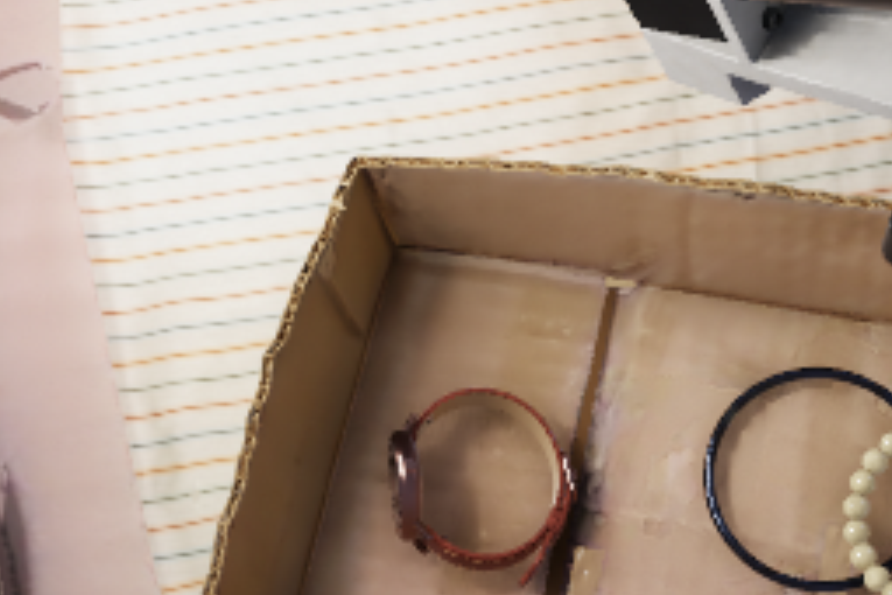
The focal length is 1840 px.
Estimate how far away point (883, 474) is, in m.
0.554
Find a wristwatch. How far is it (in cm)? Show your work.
Location: (404, 502)
Opposite edges: (388, 448), (569, 508)
Apparent span = sqrt((569 - 388)^2 + (508 - 448)^2) = 191 px
Physical span: about 5.7 cm
Distance = focal length * physical span / apparent span = 1840 * 5.7 / 191 = 54.9 cm
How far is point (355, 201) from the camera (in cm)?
54.9
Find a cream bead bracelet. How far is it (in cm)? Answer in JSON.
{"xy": [883, 586], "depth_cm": 52.9}
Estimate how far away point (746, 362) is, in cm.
57.1
